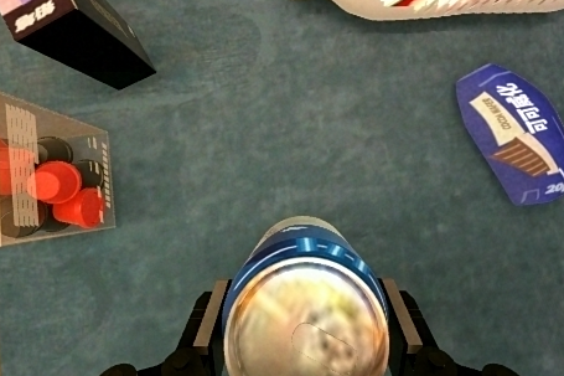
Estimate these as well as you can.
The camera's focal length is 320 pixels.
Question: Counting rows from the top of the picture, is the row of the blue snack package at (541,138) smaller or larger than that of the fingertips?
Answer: Smaller

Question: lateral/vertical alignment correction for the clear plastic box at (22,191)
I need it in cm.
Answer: Left by 15.4 centimetres and up by 3.2 centimetres

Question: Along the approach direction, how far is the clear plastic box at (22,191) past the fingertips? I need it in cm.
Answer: Approx. 4.4 centimetres

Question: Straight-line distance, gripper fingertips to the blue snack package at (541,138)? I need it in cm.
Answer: Approx. 23.5 centimetres

